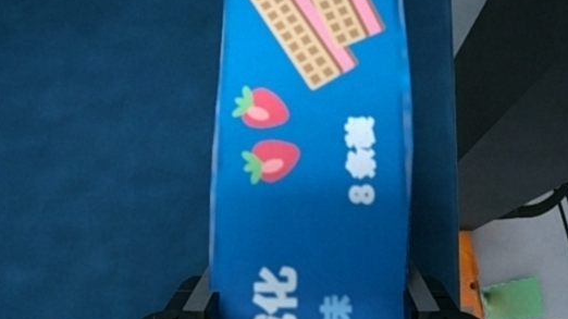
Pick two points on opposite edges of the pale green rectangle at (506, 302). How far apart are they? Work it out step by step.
Physical size ≈ 10.3 cm
Endpoints: (483, 307), (540, 295)
Size in pixels = √((540 - 483)² + (307 - 295)²) = 58 px
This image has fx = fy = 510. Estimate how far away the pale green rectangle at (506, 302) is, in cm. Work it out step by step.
Distance from the camera = focal length × physical size / size in pixels = 510 × 10.3 / 58 = 90.6 cm
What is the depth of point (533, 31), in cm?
38.0
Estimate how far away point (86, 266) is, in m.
0.222
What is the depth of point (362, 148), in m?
0.136
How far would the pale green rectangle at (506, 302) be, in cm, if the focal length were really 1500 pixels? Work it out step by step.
Distance from the camera = focal length × physical size / size in pixels = 1500 × 10.3 / 58 = 266.4 cm
